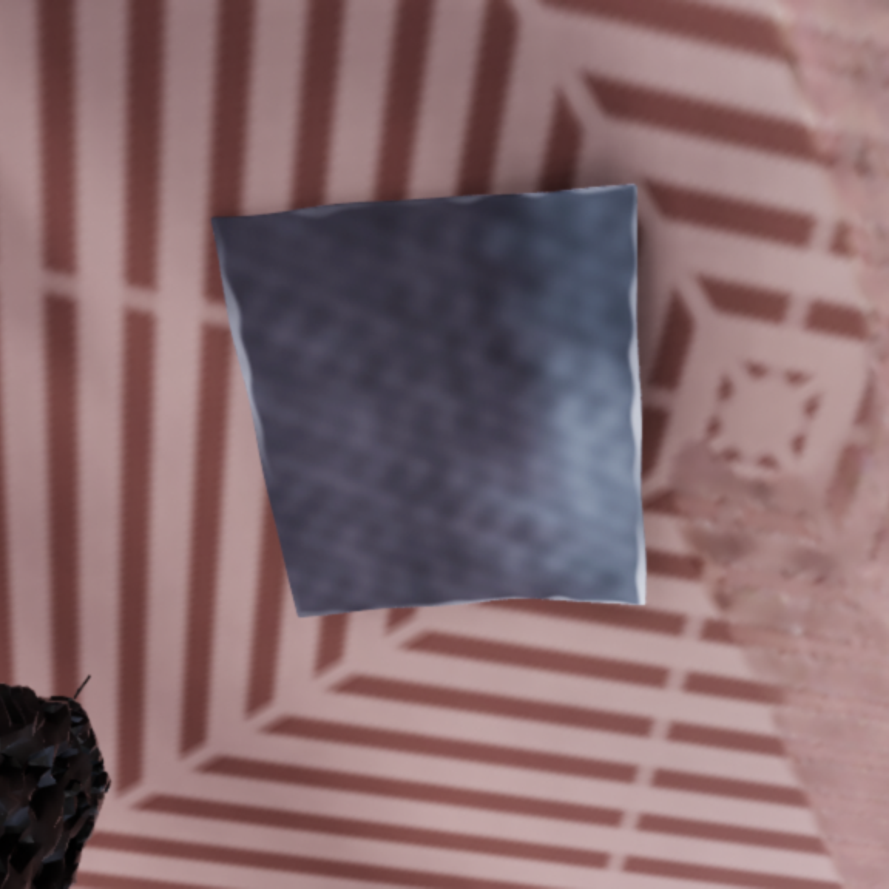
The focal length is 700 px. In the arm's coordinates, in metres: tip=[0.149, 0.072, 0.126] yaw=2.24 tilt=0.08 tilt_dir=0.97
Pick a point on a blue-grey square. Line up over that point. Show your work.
Blue-grey square: pixel (519, 329)
Going straight down, the gripper lands at: (502, 525)
Offset right in the picture ≈ 0.003 m
Offset up in the picture ≈ 0.037 m
Picture right, in the arm's axes = (cos(yaw), sin(yaw)) = (cos(2.24), sin(2.24)) = (-0.620, 0.784)
Picture up, in the arm's axes = (-sin(yaw), cos(yaw)) = (-0.784, -0.620)
Move = offset right * picture right + offset up * picture up = 0.003 * (-0.620, 0.784) + 0.037 * (-0.784, -0.620) = (-0.031, -0.021) m
New position = tip + move = (0.149, 0.072) + (-0.031, -0.021) = (0.118, 0.051) m
Length of the move = sqrt((-0.031)^2 + (-0.021)^2) = 0.037 m
Lined up already (within 0.02 m)? 0.037 >= 0.02, so no
